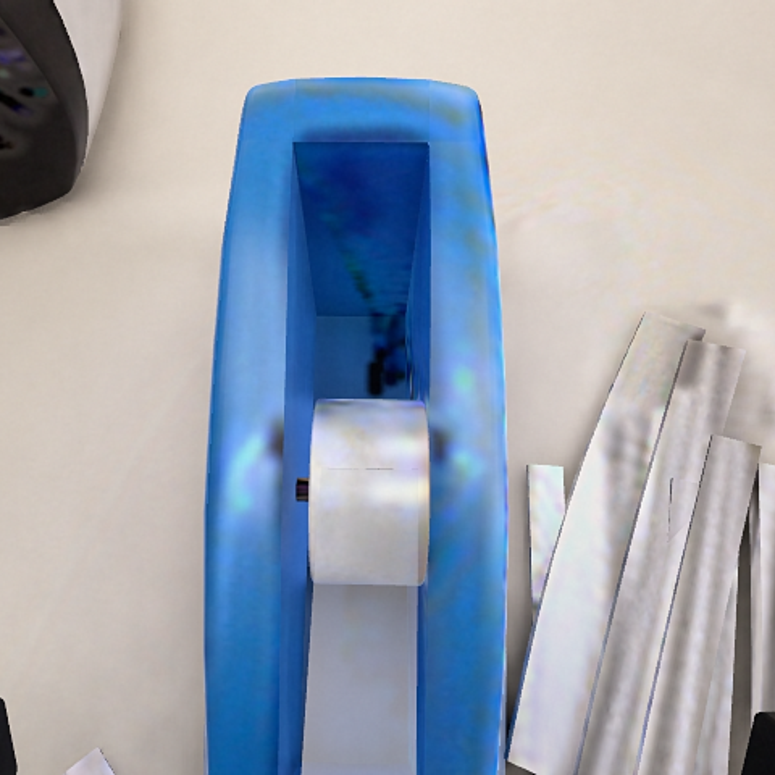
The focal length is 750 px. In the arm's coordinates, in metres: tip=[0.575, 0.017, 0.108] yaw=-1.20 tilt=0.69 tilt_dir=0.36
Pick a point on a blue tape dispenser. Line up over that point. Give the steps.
Blue tape dispenser: at (347, 585)
Spot straight below the gripper: (373, 728)
Gap right in the image ≈ -0.004 m
Gap up in the image ≈ 0.023 m
Image right, in the arm's axes = (cos(yaw), sin(yaw)) = (cos(-1.20), sin(-1.20)) = (0.362, -0.932)
Image up, in the arm's axes = (-sin(yaw), cos(yaw)) = (0.932, 0.362)
Move = gap right · image right + gap up · image up = -0.004 · (0.362, -0.932) + 0.023 · (0.932, 0.362) = (0.020, 0.012) m
New position = tip + move = (0.575, 0.017) + (0.020, 0.012) = (0.595, 0.029) m
Length of the move = √(0.020² + 0.012²) = 0.023 m
Lined up before moving (within 0.02 m)? 0.023 ≥ 0.02, so no
